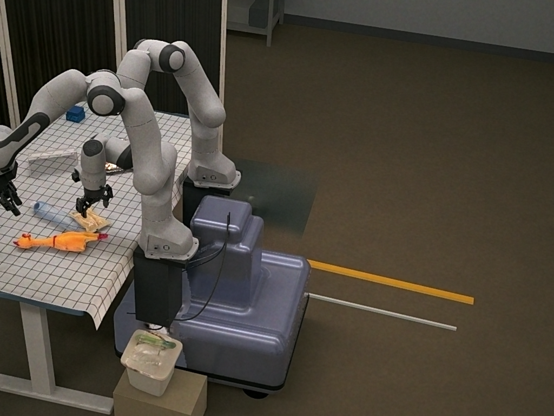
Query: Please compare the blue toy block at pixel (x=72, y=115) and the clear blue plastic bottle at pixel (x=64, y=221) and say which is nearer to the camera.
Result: The clear blue plastic bottle.
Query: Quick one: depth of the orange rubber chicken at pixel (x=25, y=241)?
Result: 3.05 metres.
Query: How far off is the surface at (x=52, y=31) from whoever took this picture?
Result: 4.01 metres.
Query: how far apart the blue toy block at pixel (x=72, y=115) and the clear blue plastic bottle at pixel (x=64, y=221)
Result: 0.83 metres.
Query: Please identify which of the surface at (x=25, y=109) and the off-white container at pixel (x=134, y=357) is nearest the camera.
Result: The off-white container at pixel (x=134, y=357).
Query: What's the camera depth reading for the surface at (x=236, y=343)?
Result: 3.27 metres.
